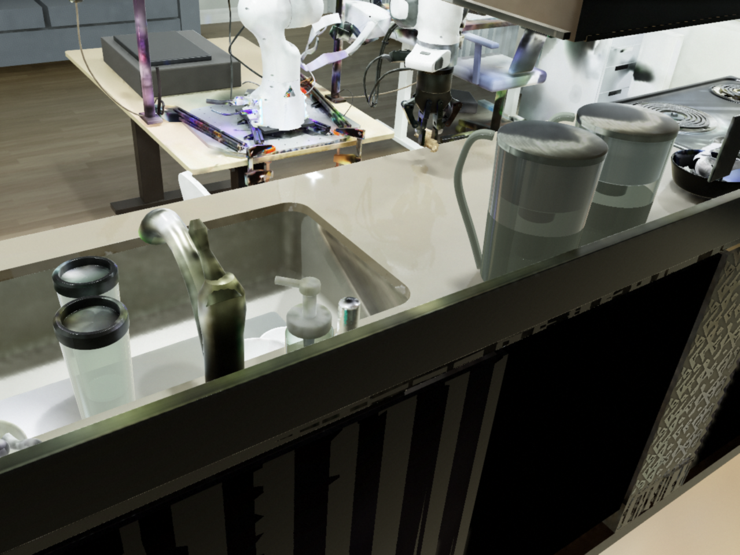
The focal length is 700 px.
What's the distance between the cylindrical container at pixel <94, 347> and the tap lever at pixel <210, 265> (m)? No need to be exact. Number only. 0.25
Quick one: depth of point <241, 350> (m)? No need to be exact. Number only. 0.87
Give the range difference of the water pitcher at pixel <536, 219> relative to the soap dispenser at pixel <302, 316>. Report lengths in m. No need to be exact. Number only. 0.19
Does the cylindrical container at pixel <94, 347> appear deeper in the image than the dark grey slab at pixel <176, 47>? (Y/N) N.
depth of the tap lever at pixel <210, 265>
Report lengths in m. No need to be exact. Number only. 0.81
Which has more distance from the camera: point <439, 72> or point <148, 61>? point <148, 61>
Is point <559, 492> farther from the camera than point <273, 143>? (Y/N) N.
